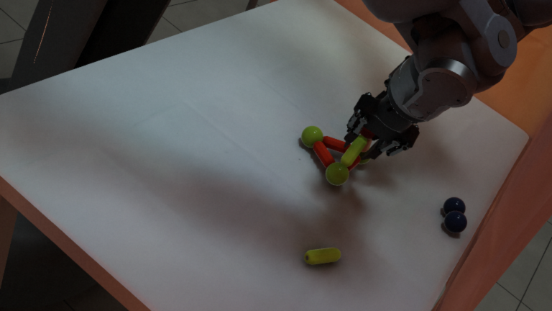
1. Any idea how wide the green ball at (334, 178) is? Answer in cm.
3.3 cm
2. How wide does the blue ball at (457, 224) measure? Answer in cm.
3.4 cm
